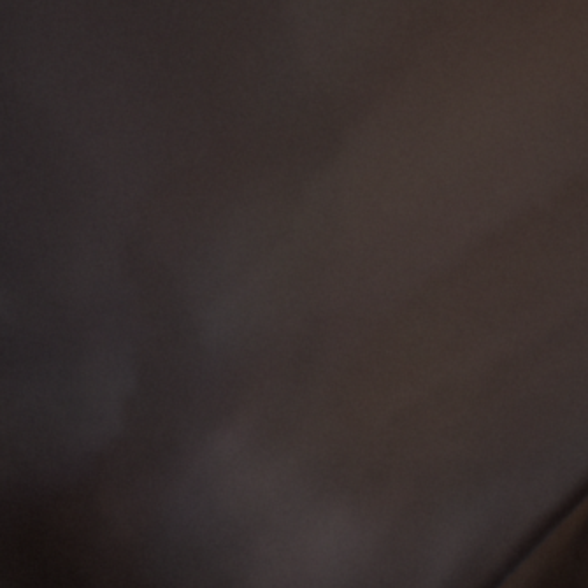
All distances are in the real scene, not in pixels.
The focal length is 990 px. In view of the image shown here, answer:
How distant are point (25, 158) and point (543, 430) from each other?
43 mm

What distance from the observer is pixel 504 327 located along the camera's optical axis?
0.061 meters

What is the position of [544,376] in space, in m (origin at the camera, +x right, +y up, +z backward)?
(0.017, -0.006, -0.065)

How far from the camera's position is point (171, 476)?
0.200 ft

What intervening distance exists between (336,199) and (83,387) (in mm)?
17

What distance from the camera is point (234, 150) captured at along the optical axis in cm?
4.4

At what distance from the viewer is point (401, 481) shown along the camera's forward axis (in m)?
0.066

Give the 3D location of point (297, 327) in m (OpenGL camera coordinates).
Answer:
(0.000, -0.002, -0.055)

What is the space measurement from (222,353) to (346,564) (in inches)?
0.86

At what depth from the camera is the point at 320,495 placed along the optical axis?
0.065m

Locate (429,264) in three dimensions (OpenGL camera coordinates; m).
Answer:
(0.008, 0.002, -0.055)

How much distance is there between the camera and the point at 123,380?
0.054 m

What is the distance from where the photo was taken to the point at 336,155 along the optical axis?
0.153 ft

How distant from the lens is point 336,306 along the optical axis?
55 millimetres

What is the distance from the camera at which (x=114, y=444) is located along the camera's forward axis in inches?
2.30

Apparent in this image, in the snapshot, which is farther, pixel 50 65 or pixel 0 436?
pixel 0 436

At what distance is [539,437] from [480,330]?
0.013 m
